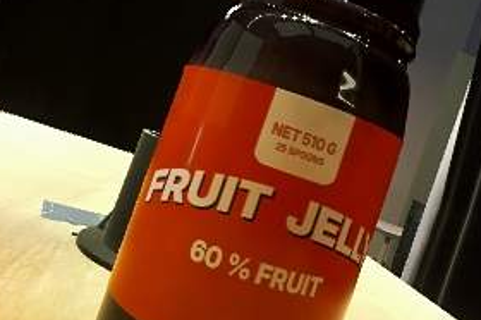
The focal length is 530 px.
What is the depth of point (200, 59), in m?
0.15
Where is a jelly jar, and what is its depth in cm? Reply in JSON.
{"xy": [225, 270], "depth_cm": 13.2}
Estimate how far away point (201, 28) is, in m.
0.94
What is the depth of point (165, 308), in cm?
13.4
